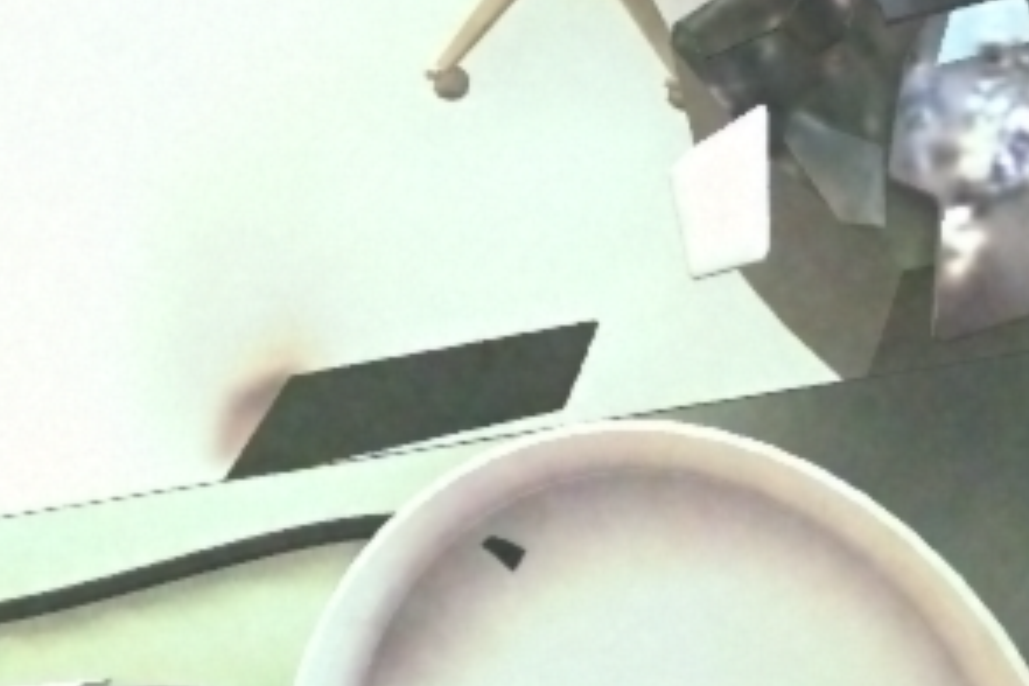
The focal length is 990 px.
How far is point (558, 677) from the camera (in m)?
0.34
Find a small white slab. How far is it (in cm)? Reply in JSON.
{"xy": [726, 166], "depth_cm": 36.8}
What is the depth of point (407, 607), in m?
0.36
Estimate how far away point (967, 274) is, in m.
0.69
